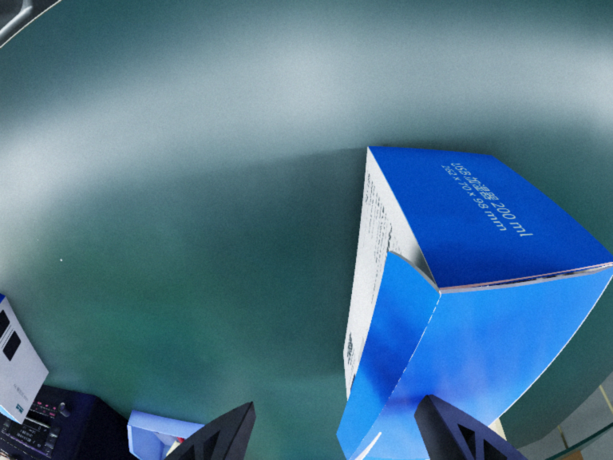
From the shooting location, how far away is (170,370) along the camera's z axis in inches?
10.53

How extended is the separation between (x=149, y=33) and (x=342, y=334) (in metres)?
0.234

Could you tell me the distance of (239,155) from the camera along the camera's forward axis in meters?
0.152

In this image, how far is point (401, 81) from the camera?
0.131 meters

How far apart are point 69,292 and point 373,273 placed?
254mm

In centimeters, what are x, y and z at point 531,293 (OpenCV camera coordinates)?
(5.7, 1.6, 6.2)

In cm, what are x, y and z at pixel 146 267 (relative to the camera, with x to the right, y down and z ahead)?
(-11.1, 2.6, 19.3)

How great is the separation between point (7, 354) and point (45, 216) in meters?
0.232

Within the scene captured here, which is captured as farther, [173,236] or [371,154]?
[173,236]

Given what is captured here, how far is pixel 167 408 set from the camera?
0.325m

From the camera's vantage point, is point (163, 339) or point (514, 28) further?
point (163, 339)

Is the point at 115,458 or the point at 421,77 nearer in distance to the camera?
the point at 421,77

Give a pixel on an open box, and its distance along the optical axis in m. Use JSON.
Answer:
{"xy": [458, 301], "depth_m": 0.061}

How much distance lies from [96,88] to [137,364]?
0.264 meters

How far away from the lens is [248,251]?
18.5 centimetres

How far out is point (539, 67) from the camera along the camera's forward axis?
11.9 cm

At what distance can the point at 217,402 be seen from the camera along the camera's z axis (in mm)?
302

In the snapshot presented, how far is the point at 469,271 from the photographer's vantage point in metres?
0.071
